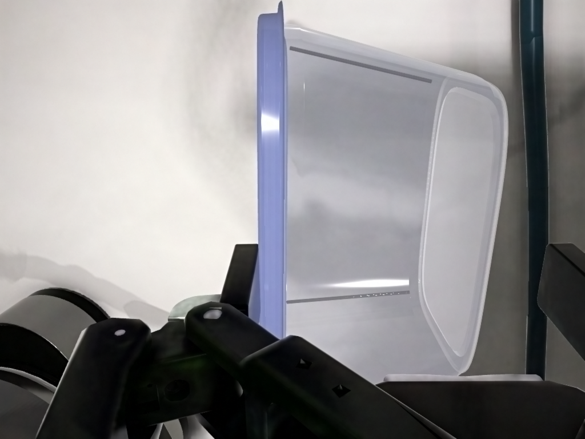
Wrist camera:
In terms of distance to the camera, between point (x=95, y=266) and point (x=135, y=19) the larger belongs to point (x=95, y=266).
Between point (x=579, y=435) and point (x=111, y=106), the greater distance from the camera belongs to point (x=111, y=106).
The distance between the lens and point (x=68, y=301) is 31.3 centimeters.
